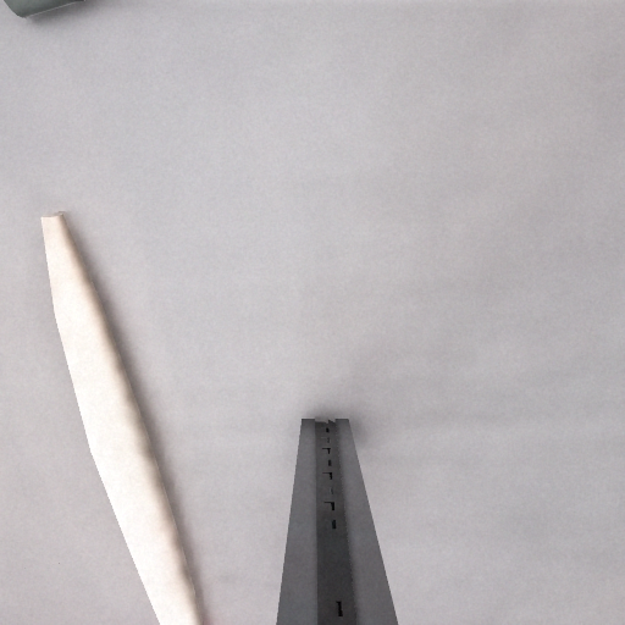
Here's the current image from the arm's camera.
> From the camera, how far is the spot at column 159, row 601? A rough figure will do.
12 centimetres
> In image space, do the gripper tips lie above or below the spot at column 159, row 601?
Above
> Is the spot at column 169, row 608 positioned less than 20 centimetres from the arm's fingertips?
Yes
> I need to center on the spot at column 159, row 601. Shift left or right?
Left
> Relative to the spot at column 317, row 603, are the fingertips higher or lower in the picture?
Higher
